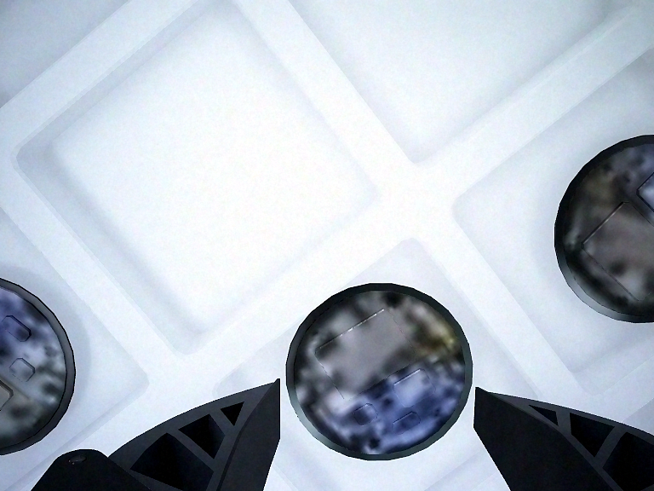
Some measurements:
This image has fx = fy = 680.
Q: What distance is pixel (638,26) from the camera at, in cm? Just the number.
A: 16.4
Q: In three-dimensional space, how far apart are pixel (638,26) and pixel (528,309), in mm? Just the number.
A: 78
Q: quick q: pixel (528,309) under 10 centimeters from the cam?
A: nope
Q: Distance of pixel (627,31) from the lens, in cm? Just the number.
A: 16.4
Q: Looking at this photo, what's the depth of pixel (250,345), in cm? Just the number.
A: 17.3
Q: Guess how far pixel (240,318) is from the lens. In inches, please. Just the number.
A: 6.8
